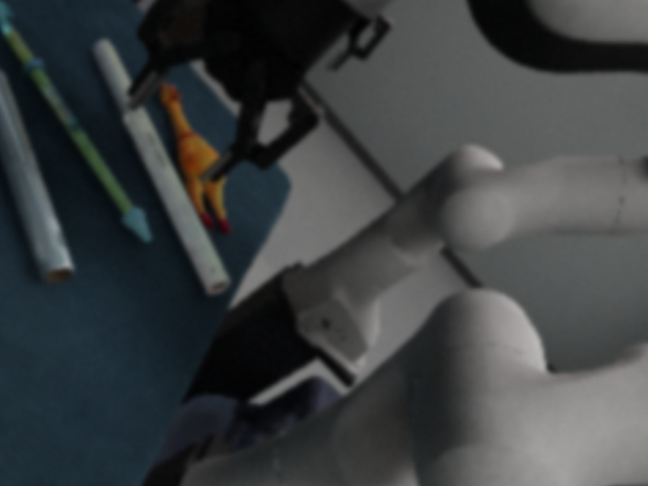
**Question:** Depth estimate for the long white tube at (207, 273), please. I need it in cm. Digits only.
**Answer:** 87.0

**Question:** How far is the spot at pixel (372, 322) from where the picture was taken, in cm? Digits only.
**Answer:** 104.2

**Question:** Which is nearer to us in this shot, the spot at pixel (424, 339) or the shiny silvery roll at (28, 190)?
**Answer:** spot at pixel (424, 339)

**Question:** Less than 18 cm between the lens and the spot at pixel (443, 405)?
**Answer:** no

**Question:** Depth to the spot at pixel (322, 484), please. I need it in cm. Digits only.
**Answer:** 52.0

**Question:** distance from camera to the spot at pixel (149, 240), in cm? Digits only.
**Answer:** 85.1

